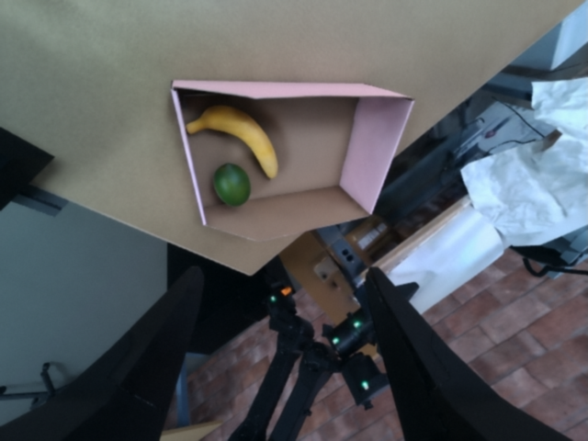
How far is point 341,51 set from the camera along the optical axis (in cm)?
35.0

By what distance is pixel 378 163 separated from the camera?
397 millimetres

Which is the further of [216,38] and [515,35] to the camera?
[515,35]

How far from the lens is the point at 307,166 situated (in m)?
0.45

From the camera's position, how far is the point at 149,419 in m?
0.08

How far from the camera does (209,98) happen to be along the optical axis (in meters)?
0.32

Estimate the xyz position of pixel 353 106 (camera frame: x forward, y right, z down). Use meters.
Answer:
(0.411, 0.107, -0.207)

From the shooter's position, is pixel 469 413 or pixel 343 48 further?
pixel 343 48

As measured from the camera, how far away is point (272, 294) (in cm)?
59.1

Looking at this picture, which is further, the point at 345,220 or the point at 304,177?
the point at 304,177

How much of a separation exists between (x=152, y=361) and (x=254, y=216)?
34.1cm

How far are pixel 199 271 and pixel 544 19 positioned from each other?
0.79 meters

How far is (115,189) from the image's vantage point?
34.6 centimetres

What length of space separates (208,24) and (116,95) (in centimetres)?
14.1

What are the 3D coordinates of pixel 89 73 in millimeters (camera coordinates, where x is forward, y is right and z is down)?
(259, -233, -168)

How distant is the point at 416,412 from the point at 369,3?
45.4 cm

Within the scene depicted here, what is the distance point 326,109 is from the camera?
1.297 ft

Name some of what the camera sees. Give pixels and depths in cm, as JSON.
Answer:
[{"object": "green lime", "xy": [231, 175], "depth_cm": 34.9}, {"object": "yellow banana", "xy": [232, 118], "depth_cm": 31.2}]
